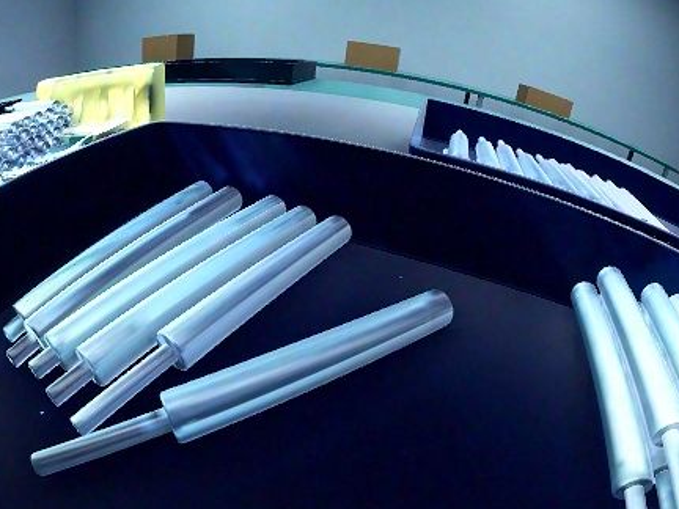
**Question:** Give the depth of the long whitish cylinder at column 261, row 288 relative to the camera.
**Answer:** roughly 13.6 centimetres

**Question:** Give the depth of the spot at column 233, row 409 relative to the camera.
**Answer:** roughly 9.1 centimetres

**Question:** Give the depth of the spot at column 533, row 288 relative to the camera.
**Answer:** roughly 17.9 centimetres

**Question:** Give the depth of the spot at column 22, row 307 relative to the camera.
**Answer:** roughly 10.5 centimetres

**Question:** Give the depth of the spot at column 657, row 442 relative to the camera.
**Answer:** roughly 8.0 centimetres

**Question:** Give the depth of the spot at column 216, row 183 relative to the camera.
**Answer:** roughly 21.2 centimetres

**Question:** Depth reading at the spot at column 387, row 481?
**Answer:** roughly 8.8 centimetres

